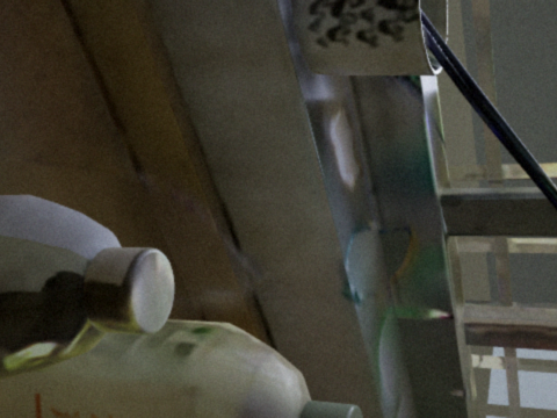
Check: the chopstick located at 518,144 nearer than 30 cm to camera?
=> no
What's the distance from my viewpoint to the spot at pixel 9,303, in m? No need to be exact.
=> 0.29
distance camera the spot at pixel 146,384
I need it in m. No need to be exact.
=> 0.36
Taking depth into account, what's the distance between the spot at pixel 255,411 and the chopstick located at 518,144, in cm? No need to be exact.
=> 23
